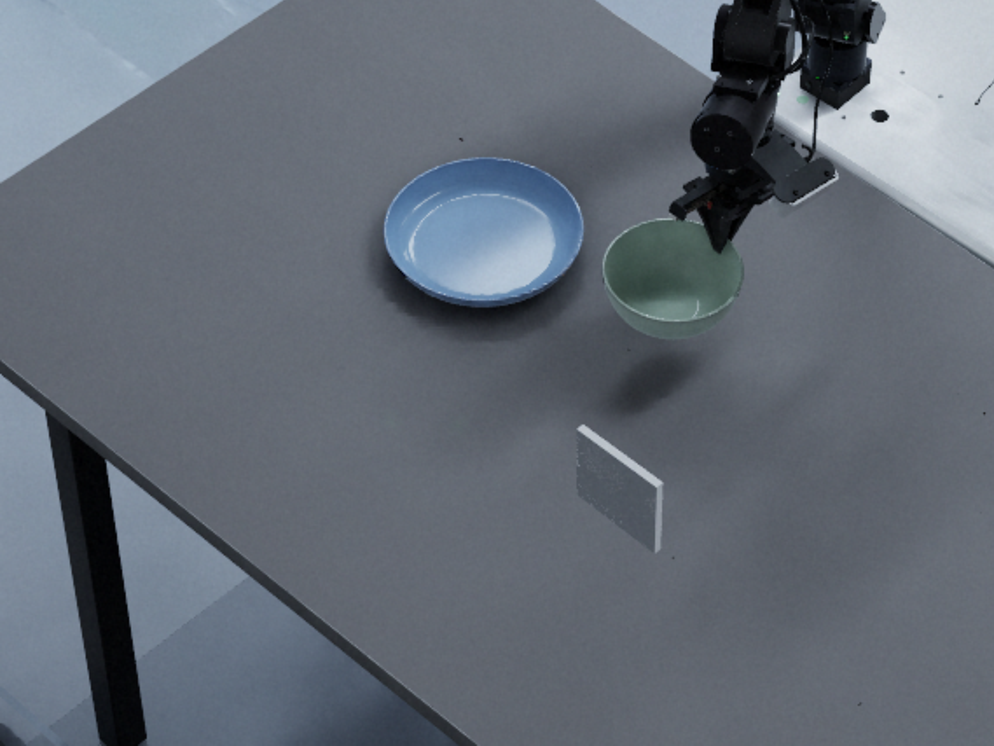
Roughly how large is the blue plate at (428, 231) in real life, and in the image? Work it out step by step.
Real size ~ 19.6 cm
Edges: (384, 232), (583, 232)
Size in the image = 583 - 384 = 199 px
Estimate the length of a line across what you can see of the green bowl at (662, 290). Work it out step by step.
Real size ~ 13.3 cm
Edges: (603, 278), (743, 278)
Size in the image = 743 - 603 = 140 px
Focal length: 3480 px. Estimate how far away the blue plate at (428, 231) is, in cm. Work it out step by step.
Distance = focal length * real size / size in the image = 3480 * 19.6 / 199 = 342.8 cm
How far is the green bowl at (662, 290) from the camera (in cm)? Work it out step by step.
Distance = focal length * real size / size in the image = 3480 * 13.3 / 140 = 330.6 cm
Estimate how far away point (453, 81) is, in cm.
361.4
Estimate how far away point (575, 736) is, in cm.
303.5
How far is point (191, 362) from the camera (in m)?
3.33
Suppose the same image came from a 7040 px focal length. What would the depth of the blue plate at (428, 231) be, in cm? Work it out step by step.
Distance = focal length * real size / size in the image = 7040 * 19.6 / 199 = 693.4 cm
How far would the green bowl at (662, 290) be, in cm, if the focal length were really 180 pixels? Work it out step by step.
Distance = focal length * real size / size in the image = 180 * 13.3 / 140 = 17.1 cm
